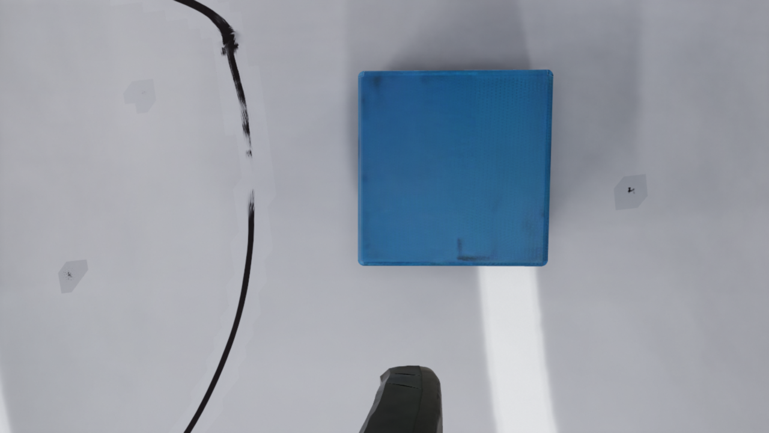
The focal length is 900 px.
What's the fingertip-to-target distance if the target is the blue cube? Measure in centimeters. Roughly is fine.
12 cm.

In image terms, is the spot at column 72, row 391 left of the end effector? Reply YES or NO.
YES.

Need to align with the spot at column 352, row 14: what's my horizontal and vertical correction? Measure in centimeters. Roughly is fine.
Left: 6 cm and up: 3 cm.

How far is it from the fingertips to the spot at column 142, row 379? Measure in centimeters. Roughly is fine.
22 cm.

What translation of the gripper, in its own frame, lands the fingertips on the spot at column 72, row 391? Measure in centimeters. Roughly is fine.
Left: 15 cm, down: 9 cm and forward: 15 cm.

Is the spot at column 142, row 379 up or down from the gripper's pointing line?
Down.

